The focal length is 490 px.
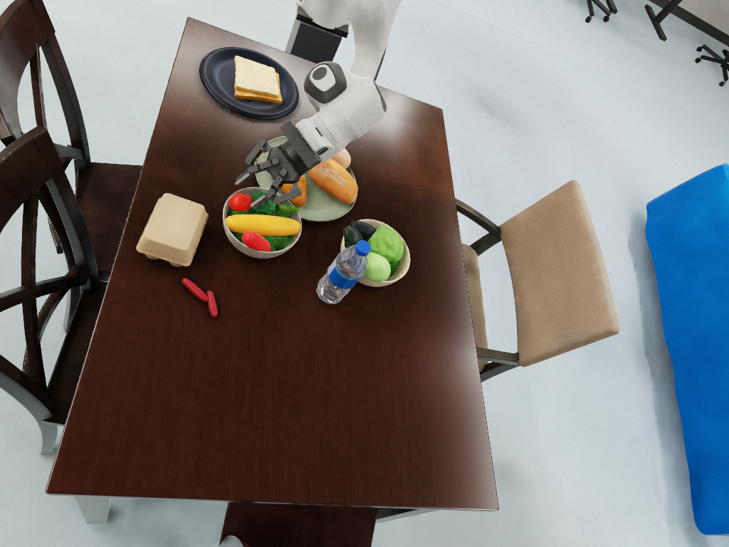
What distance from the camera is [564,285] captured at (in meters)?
1.441

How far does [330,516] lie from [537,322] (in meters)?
0.791

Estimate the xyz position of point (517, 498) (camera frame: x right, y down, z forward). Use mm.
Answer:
(590, 864, 1895)

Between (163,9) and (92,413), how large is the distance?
7.573ft

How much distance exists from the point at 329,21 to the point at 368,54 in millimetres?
563

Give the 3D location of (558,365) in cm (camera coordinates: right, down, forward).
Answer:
(91.7, 43.6, 232.8)

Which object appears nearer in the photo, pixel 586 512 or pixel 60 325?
pixel 60 325

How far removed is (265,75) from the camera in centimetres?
130.9

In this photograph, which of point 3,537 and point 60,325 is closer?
point 3,537

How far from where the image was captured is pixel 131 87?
2.114 metres

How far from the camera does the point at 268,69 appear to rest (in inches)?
52.21

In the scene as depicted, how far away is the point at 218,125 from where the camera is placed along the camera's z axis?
3.950 feet

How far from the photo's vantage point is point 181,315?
3.066ft

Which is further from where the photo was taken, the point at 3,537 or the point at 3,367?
the point at 3,537

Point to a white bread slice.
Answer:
(249, 82)

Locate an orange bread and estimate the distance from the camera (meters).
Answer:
(337, 186), 1.189 meters

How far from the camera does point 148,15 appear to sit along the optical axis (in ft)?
7.782

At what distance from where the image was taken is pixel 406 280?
1.202 m

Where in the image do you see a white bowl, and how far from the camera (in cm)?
(250,192), 107.7 cm

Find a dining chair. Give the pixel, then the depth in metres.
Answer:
(23, 154), 0.827 metres

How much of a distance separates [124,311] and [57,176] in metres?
0.285

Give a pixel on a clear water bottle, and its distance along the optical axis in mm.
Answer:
[344,273], 963 mm
